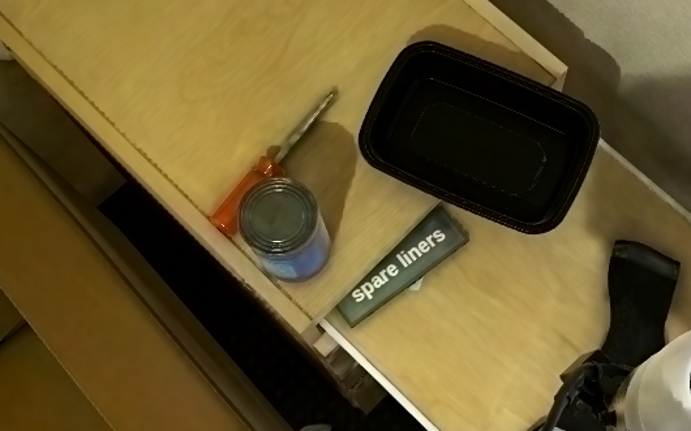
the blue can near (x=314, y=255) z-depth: 96.8 cm.
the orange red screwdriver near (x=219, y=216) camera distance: 102.0 cm.
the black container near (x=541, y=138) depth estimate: 104.3 cm.
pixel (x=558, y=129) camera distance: 104.2 cm.
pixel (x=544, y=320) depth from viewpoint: 102.3 cm.
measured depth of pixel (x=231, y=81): 109.5 cm.
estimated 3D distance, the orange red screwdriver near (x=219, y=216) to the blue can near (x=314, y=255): 11.6 cm.
